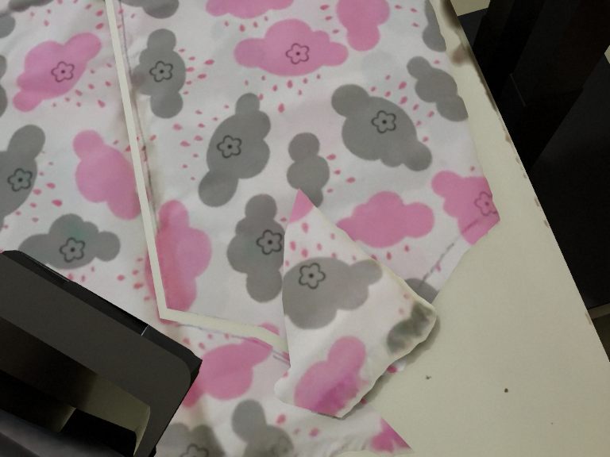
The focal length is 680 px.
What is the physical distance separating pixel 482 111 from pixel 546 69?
42.1 centimetres

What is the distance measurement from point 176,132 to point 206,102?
27 millimetres

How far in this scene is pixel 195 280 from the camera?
0.389 meters

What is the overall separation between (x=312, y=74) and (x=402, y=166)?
8.3cm

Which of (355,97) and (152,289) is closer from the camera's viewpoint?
(152,289)

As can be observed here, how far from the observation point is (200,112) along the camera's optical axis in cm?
42.4

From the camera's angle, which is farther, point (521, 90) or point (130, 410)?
point (521, 90)

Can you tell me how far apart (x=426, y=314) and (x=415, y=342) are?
1.7cm

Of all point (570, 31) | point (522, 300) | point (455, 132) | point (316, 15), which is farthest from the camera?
point (570, 31)

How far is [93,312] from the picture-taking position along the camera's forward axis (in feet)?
0.563

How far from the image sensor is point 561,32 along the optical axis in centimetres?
72.3

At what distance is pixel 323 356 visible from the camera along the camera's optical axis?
369 mm

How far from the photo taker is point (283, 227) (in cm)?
39.8

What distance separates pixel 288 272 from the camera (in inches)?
15.21

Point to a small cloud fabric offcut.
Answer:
(364, 316)

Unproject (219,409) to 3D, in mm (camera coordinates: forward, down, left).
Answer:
(362, 96, 45)

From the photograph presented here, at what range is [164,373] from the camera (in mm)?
172

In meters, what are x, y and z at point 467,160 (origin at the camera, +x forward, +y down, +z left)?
(0.407, -0.041, -0.097)
